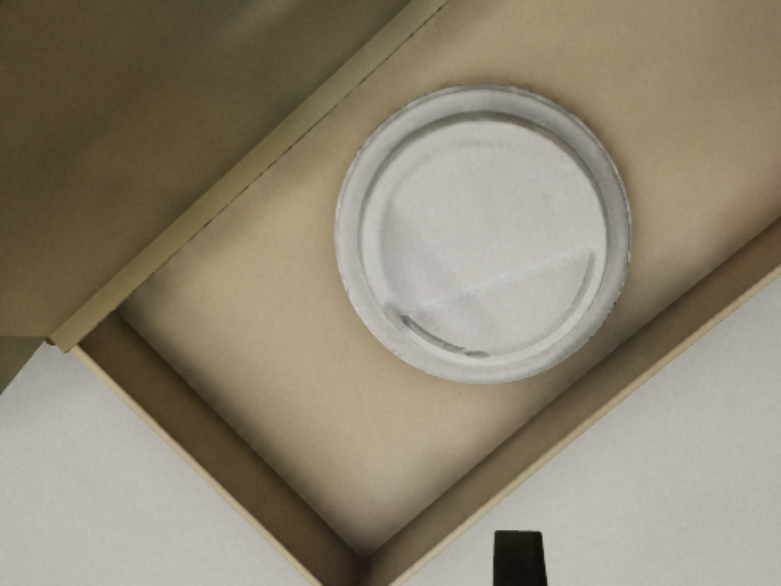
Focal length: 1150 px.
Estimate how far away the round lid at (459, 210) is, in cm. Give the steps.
Actual size ≈ 9.1 cm
Endpoints: (376, 127), (588, 339)
Apparent size = √((588 − 376)² + (339 − 127)²) = 300 px
Depth = focal length × actual size / apparent size = 1150 × 9.1 / 300 = 34.9 cm
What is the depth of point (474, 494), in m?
0.359
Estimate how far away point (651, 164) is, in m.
0.355
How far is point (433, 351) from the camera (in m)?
0.350
